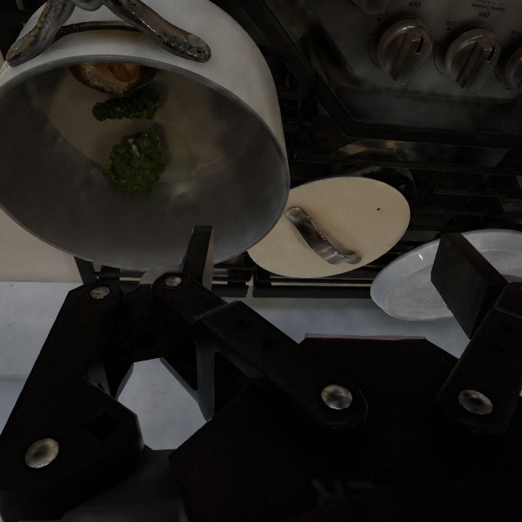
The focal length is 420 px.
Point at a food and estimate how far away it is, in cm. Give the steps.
Location: (131, 174)
Opposite edges: (108, 180), (162, 154)
Apparent size = √((162 - 108)² + (180 - 154)²) = 60 px
Real size ≈ 5.4 cm
Distance = focal length · real size / apparent size = 420 · 5.4 / 60 = 37.8 cm
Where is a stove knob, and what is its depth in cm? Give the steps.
Location: (483, 53)
Opposite edges: (451, 44), (491, 70)
Apparent size = √((491 - 451)² + (70 - 44)²) = 48 px
Real size ≈ 4.0 cm
Distance = focal length · real size / apparent size = 420 · 4.0 / 48 = 35.0 cm
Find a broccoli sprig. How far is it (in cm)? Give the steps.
Location: (138, 104)
Opposite edges: (98, 120), (161, 97)
Apparent size = √((161 - 98)² + (120 - 97)²) = 67 px
Real size ≈ 4.8 cm
Distance = focal length · real size / apparent size = 420 · 4.8 / 67 = 30.1 cm
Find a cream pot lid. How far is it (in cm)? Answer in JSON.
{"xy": [320, 233], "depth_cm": 47.9}
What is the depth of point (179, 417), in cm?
60.1
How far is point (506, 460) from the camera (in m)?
0.07
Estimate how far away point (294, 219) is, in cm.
47.5
